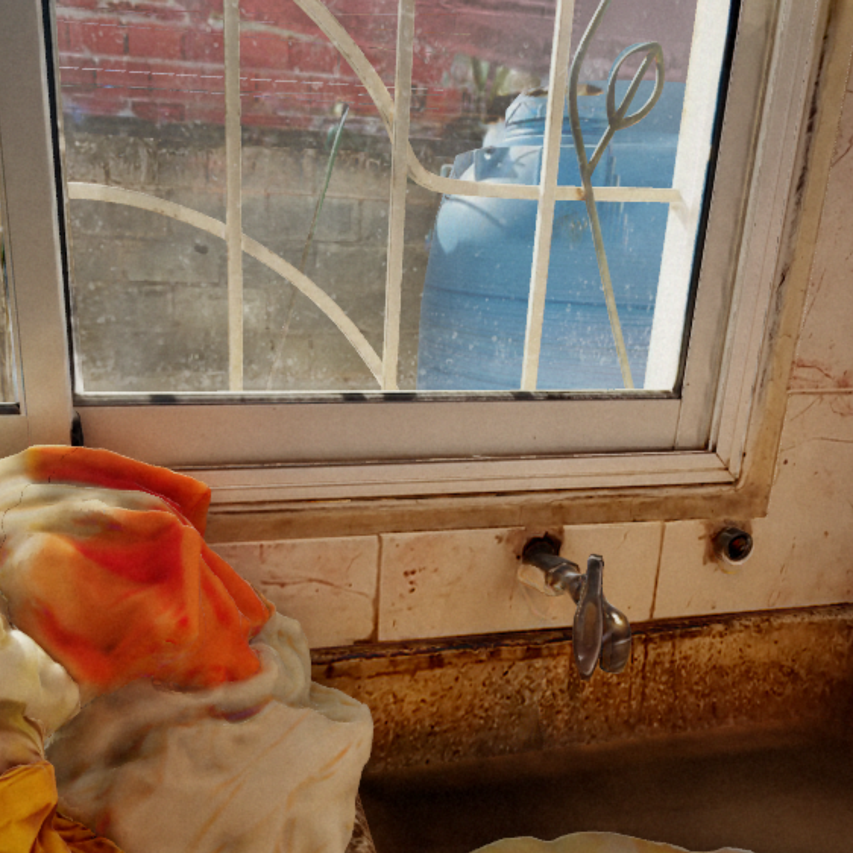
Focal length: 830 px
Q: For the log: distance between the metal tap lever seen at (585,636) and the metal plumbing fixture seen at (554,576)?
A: The estimated distance from the metal plumbing fixture seen at (554,576) to the metal tap lever seen at (585,636) is 77 millimetres.
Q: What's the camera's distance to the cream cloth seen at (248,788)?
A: The cream cloth seen at (248,788) lies at roughly 488 millimetres from the camera.
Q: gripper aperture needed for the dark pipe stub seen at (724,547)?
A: To grasp the dark pipe stub seen at (724,547), the gripper must open about 37 millimetres.
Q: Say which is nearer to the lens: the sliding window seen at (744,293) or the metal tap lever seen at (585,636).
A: The nearer to the camera, of the sliding window seen at (744,293) and the metal tap lever seen at (585,636), is the metal tap lever.
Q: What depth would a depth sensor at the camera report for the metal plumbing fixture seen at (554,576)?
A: The metal plumbing fixture seen at (554,576) appears at a camera distance of 672 millimetres.
